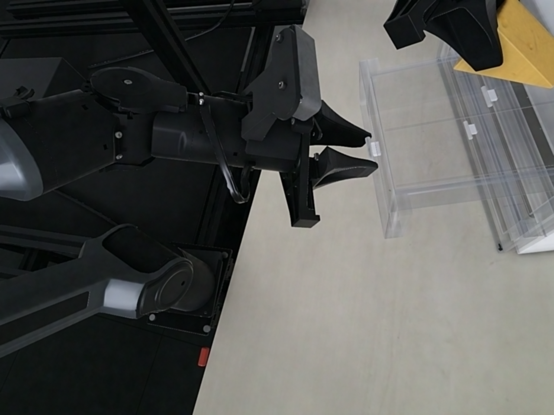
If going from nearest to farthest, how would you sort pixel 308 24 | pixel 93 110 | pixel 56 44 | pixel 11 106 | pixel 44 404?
pixel 11 106
pixel 93 110
pixel 308 24
pixel 56 44
pixel 44 404

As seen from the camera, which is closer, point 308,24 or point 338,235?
point 338,235

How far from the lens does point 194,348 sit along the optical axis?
4.097 ft

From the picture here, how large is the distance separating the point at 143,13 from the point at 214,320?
1.306 ft

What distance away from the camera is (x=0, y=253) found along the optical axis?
5.266 ft

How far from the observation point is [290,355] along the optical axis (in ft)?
1.531

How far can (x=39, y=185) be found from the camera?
0.216 m

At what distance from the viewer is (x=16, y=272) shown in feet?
1.948

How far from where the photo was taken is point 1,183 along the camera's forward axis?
0.204 metres

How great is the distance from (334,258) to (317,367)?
0.485 ft

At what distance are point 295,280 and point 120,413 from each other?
111.6 cm

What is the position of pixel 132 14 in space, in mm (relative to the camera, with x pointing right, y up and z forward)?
(-164, 219, 394)

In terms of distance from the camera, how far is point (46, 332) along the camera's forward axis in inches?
11.08

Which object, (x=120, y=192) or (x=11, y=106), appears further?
(x=120, y=192)

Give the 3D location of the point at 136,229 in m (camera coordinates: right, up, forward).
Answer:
(-0.161, -0.025, 0.395)

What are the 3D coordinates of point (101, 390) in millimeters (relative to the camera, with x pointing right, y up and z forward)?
(-644, -669, 1268)

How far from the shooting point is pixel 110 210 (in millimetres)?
627

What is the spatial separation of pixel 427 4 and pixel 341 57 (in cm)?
44.7

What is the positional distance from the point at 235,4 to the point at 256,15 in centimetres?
75.9

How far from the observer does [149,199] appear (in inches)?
24.32

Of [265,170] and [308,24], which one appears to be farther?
[308,24]

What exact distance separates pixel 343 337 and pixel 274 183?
0.836 feet

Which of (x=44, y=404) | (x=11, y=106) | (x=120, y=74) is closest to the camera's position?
(x=11, y=106)
